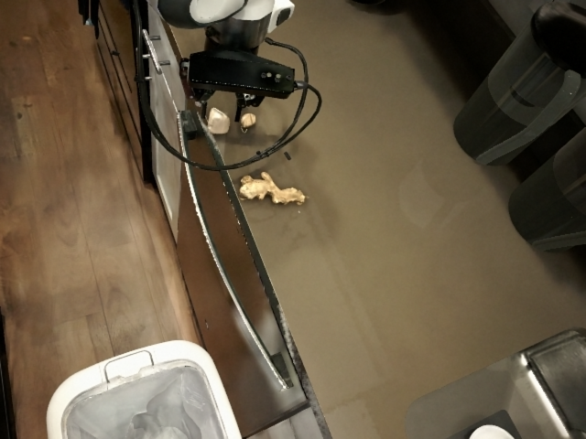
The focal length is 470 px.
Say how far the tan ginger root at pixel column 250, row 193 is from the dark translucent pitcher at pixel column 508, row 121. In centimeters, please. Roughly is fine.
45

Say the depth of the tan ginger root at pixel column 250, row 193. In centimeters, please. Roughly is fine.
73

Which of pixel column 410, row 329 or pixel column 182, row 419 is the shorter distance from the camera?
pixel column 410, row 329

